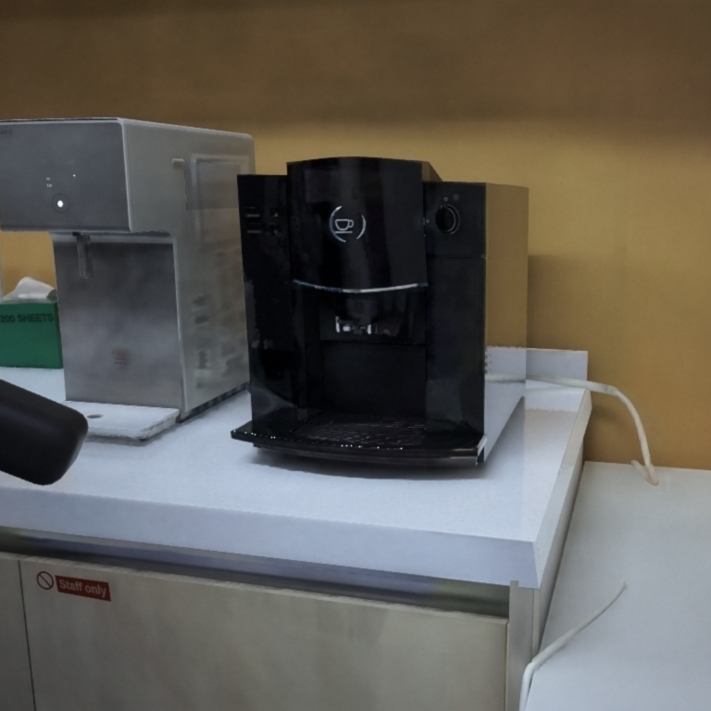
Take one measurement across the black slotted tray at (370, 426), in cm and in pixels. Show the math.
Actual size ~ 13.7 cm
Opposite edges: (308, 422), (421, 431)
Size in pixels = sqrt((421 - 308)**2 + (431 - 422)**2) = 113 px
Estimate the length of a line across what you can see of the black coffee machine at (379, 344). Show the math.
Actual size ~ 32.0 cm
Opposite edges: (376, 463), (384, 158)
Size in pixels = sqrt((384 - 376)**2 + (463 - 158)**2) = 305 px
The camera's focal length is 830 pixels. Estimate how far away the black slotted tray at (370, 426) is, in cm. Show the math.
Depth = focal length * actual size / size in pixels = 830 * 13.7 / 113 = 100.6 cm
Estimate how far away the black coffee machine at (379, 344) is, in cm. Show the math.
Depth = focal length * actual size / size in pixels = 830 * 32.0 / 305 = 87.1 cm
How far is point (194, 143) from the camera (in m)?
1.093
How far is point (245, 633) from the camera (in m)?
0.865
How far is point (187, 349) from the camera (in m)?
1.100
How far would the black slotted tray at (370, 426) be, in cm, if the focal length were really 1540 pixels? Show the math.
Depth = focal length * actual size / size in pixels = 1540 * 13.7 / 113 = 186.7 cm
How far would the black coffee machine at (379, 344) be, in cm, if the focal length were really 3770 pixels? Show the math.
Depth = focal length * actual size / size in pixels = 3770 * 32.0 / 305 = 395.5 cm
